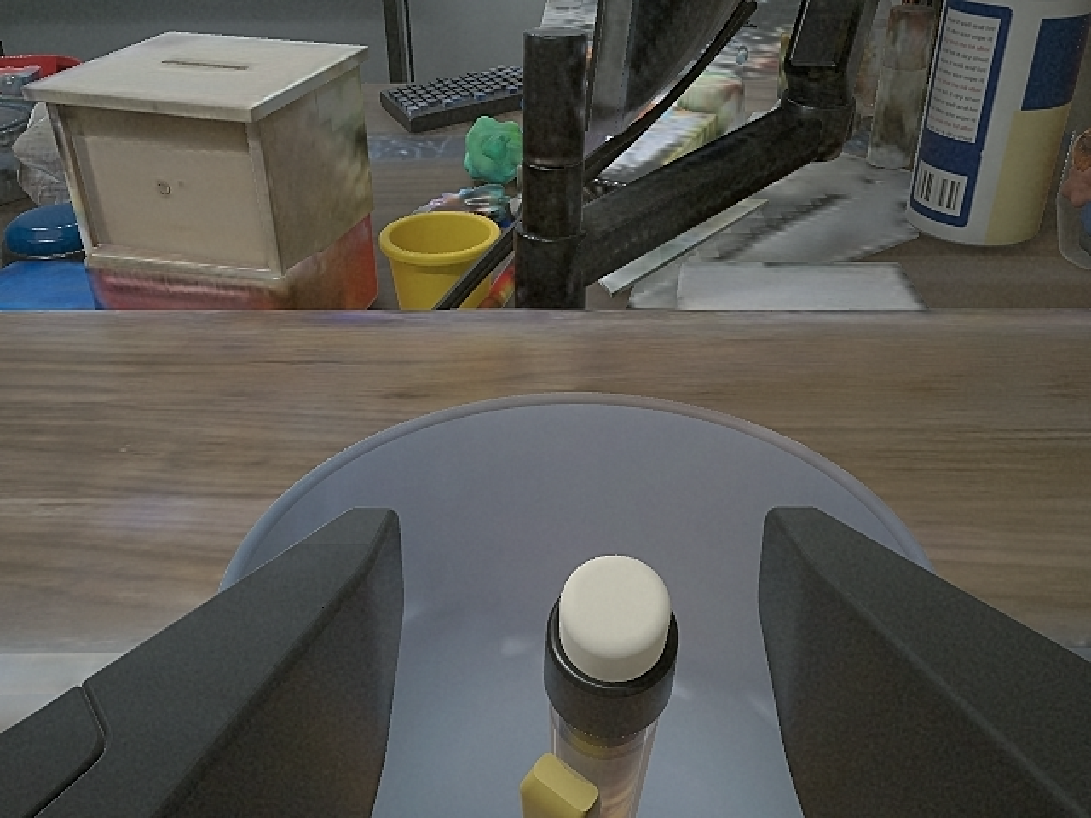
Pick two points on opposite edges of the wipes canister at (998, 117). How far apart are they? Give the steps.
Real span ≈ 10.2 cm
Opposite edges: (925, 104), (1063, 129)
Apparent span = √((1063 − 925)² + (129 − 104)²) = 140 px
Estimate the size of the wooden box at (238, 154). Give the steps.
Real span ≈ 18.8 cm
Opposite edges: (56, 141), (369, 165)
Apparent span = √((369 − 56)² + (165 − 141)²) = 314 px
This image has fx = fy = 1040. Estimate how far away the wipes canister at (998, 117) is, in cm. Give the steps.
Depth = focal length × real span / apparent span = 1040 × 10.2 / 140 = 75.8 cm
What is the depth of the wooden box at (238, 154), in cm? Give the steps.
Depth = focal length × real span / apparent span = 1040 × 18.8 / 314 = 62.3 cm
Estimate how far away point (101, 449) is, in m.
0.454
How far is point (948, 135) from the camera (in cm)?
80.8
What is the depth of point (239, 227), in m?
0.615
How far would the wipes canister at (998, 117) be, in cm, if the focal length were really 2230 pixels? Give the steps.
Depth = focal length × real span / apparent span = 2230 × 10.2 / 140 = 162.5 cm
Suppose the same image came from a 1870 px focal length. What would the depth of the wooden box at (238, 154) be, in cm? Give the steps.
Depth = focal length × real span / apparent span = 1870 × 18.8 / 314 = 112.0 cm
